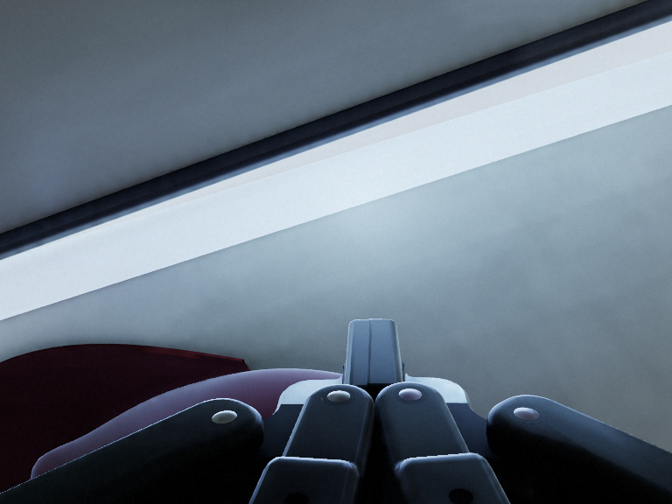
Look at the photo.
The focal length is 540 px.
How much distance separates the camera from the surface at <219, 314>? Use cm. The surface at <219, 314> lies at roughly 20.6 cm from the camera.
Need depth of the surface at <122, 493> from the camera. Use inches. The surface at <122, 493> is at a depth of 2.8 in.
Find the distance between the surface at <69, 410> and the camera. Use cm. The surface at <69, 410> is at a depth of 20.6 cm.
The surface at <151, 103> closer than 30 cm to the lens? Yes
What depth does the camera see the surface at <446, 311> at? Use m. In this image, the depth of the surface at <446, 311> is roughly 0.194 m.
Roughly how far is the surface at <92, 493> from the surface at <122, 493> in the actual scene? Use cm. The surface at <122, 493> lies at a distance from the surface at <92, 493> of about 0.4 cm.
